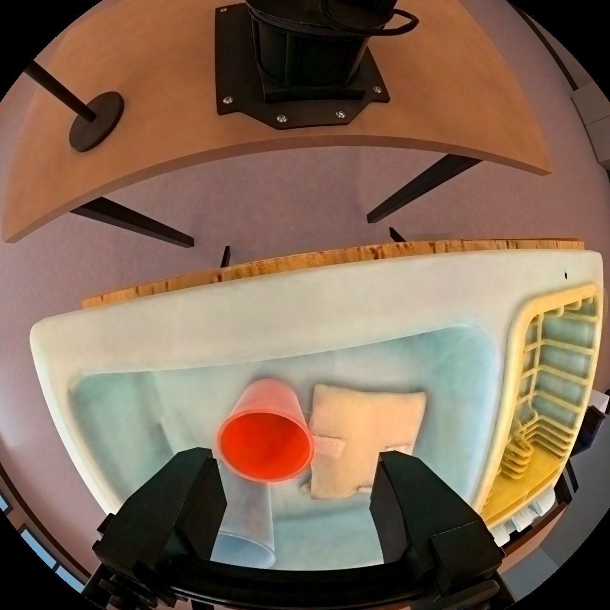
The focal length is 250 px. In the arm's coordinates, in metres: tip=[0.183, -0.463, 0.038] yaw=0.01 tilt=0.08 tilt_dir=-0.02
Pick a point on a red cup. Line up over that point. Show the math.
Red cup: at (273, 433)
Going straight down, the gripper lands at: (291, 395)
Gap right in the picture ≈ -0.011 m
Gap up in the picture ≈ -0.022 m
Picture right, in the arm's axes = (cos(yaw), sin(yaw)) = (cos(0.01), sin(0.01)) = (1.000, 0.010)
Picture up, in the arm's axes = (-sin(yaw), cos(yaw)) = (-0.010, 1.000)
Move = gap right · picture right + gap up · picture up = -0.011 · (1.000, 0.010) + (-0.022) · (-0.010, 1.000) = (-0.011, -0.022) m
New position = tip + move = (0.183, -0.463) + (-0.011, -0.022) = (0.172, -0.485) m
Length of the move = √((-0.011)² + (-0.022)²) = 0.025 m
Lined up to begin with (within 0.02 m)? 0.025 ≥ 0.02, so no
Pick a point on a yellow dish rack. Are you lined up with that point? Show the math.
Yellow dish rack: at (503, 497)
Going straight down, the gripper lands at: (291, 395)
Gap right in the picture ≈ 0.158 m
Gap up in the picture ≈ -0.093 m
Picture right, in the arm's axes = (cos(yaw), sin(yaw)) = (cos(0.01), sin(0.01)) = (1.000, 0.010)
Picture up, in the arm's axes = (-sin(yaw), cos(yaw)) = (-0.010, 1.000)
Move = gap right · picture right + gap up · picture up = 0.158 · (1.000, 0.010) + (-0.093) · (-0.010, 1.000) = (0.159, -0.091) m
New position = tip + move = (0.183, -0.463) + (0.159, -0.091) = (0.342, -0.554) m
Length of the move = √(0.159² + (-0.091)²) = 0.183 m
Lined up (within 0.02 m)? 0.183 ≥ 0.02, so no
